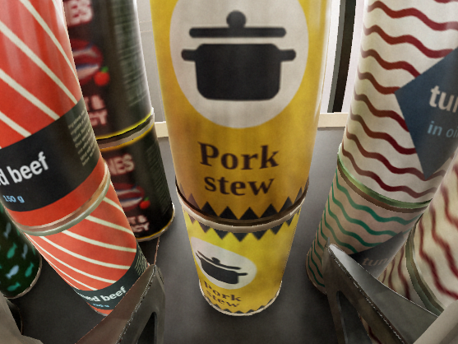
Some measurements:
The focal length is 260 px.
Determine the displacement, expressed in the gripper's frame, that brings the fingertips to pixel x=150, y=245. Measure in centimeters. Left by 6.2 cm, down by 5.5 cm and forward by 6.1 cm.
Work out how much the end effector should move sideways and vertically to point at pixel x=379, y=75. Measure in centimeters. Right by 4.4 cm and up by 7.7 cm.
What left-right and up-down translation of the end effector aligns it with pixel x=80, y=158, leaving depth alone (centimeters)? Left by 6.0 cm and up by 4.7 cm.
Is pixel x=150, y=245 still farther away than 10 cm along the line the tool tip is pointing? No.
